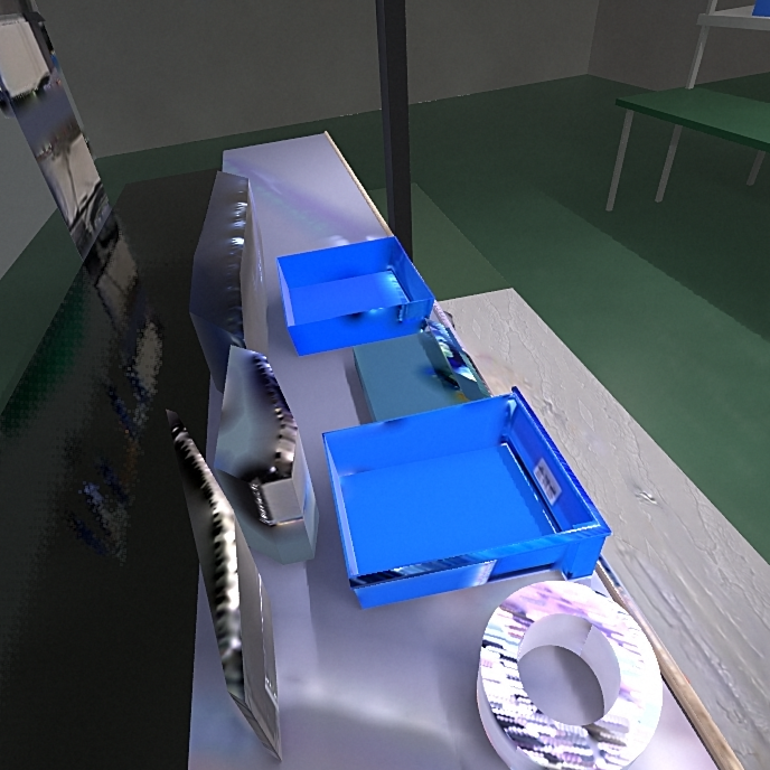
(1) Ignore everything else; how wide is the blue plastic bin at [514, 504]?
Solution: 25.5 cm
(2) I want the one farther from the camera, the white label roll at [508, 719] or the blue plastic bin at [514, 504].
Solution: the blue plastic bin
